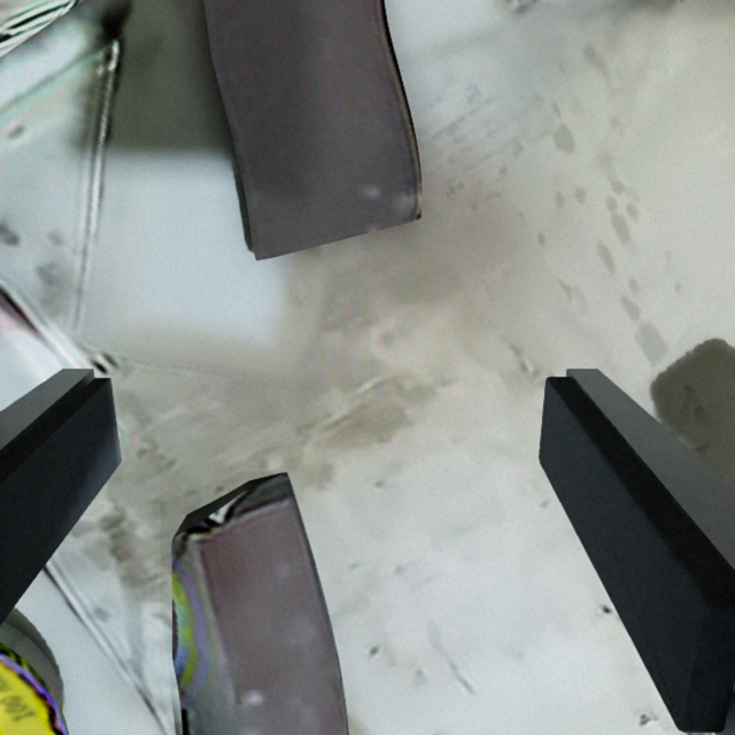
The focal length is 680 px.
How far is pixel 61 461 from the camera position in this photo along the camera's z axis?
0.242 feet

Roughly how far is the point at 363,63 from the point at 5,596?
16.1cm

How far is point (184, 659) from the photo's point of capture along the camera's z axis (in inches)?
8.46

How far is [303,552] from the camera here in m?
0.221

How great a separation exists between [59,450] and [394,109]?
144 mm

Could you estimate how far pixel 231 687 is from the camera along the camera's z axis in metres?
0.217

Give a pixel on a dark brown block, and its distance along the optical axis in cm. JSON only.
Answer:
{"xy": [319, 115], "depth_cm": 18.3}

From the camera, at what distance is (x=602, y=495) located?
67 millimetres

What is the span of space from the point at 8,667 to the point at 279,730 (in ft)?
0.287

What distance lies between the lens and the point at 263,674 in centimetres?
21.8

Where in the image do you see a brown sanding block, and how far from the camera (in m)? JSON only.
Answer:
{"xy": [222, 562], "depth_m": 0.211}

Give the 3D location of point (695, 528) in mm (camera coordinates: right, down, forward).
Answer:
(26, 13, 54)

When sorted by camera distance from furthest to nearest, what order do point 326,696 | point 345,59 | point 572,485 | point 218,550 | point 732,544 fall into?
point 326,696 → point 218,550 → point 345,59 → point 572,485 → point 732,544

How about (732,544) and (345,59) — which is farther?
(345,59)

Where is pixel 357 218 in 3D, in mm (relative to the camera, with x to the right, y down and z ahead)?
(-3, -41, 191)

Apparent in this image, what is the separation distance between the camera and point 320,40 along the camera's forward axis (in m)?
0.178

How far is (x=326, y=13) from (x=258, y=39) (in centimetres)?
1.9

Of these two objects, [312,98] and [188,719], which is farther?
[188,719]

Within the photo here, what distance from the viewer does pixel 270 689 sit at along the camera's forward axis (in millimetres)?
220
